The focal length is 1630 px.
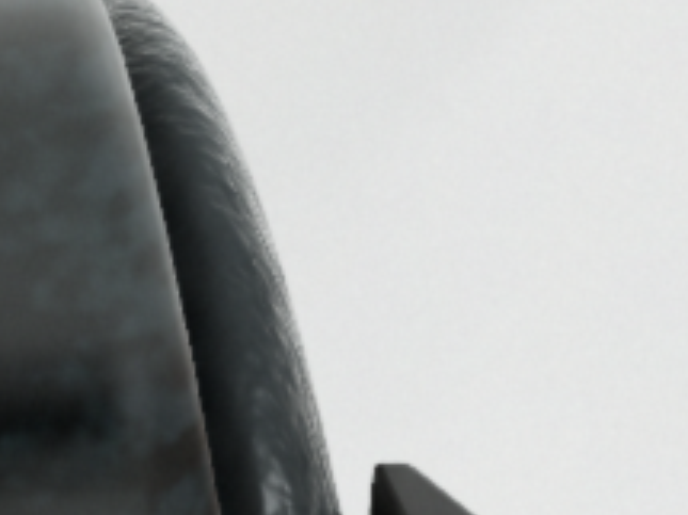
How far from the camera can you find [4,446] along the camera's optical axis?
0.10 metres

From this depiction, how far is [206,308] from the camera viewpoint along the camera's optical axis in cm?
11.1

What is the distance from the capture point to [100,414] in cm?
10.0

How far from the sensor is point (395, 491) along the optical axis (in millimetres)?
115

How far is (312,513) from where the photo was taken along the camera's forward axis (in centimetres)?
10.8

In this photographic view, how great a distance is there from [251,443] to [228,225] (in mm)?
17

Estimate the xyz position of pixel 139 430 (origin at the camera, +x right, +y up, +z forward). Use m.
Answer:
(-0.013, -0.011, 0.100)

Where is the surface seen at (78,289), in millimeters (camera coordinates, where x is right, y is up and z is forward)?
(-17, -2, 104)

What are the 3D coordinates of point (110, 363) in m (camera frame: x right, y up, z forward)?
(-0.015, -0.007, 0.101)

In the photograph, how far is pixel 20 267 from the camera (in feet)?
0.34

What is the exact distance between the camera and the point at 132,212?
0.358 ft

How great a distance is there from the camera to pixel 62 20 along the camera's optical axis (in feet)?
0.40

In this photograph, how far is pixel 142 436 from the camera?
100mm
